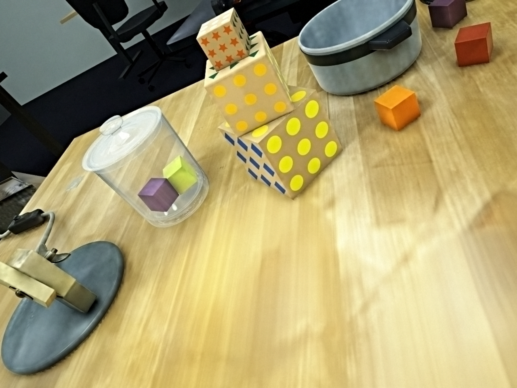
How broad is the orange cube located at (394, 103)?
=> 3.8 cm.
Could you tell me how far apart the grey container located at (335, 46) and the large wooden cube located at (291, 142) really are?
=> 12.3 cm.
